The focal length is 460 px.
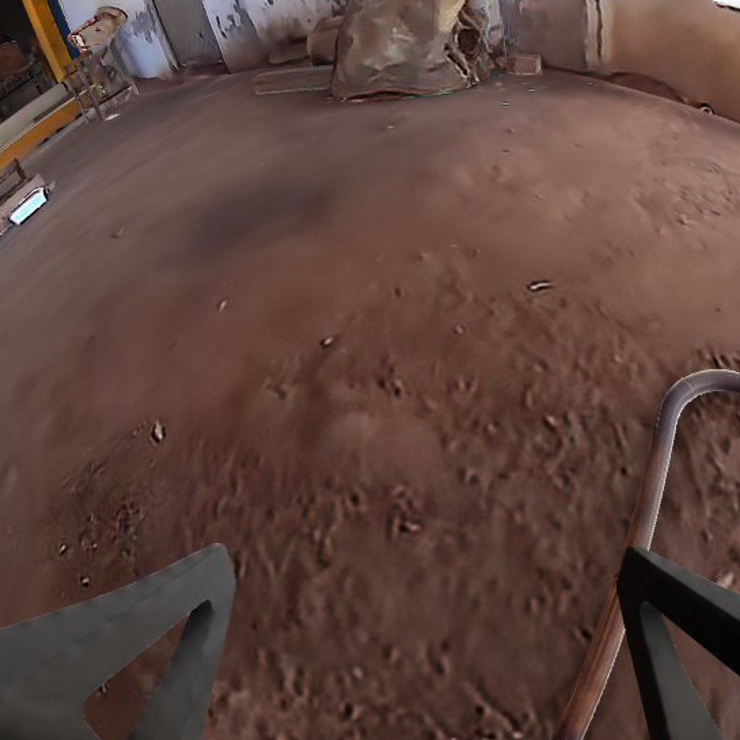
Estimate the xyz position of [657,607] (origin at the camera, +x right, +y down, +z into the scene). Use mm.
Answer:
(60, 51, 75)

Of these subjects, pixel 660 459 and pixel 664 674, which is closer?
pixel 664 674

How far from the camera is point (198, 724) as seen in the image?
0.258 ft

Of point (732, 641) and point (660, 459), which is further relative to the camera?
point (660, 459)

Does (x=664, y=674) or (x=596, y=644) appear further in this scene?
(x=596, y=644)

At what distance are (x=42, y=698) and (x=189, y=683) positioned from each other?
4.6cm

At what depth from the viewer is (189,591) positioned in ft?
0.282

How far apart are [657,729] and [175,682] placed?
0.351ft

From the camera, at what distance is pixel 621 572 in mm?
96

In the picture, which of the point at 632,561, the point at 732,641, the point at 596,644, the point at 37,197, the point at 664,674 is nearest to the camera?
the point at 732,641

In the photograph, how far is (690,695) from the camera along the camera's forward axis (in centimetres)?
6.5

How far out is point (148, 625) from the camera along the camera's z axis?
0.231 ft

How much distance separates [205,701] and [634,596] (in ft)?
0.341

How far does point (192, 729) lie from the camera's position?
76mm

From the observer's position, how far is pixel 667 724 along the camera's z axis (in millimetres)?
62

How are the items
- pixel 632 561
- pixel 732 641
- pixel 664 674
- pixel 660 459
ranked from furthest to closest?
pixel 660 459, pixel 632 561, pixel 664 674, pixel 732 641

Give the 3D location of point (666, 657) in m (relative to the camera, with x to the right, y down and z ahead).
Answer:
(0.064, 0.064, 0.073)

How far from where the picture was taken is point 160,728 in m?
0.072

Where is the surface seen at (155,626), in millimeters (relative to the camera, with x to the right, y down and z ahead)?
(-42, 47, 72)

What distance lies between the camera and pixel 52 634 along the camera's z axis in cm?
5.2

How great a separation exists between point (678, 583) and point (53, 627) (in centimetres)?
11.2

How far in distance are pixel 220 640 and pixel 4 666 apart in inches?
2.46
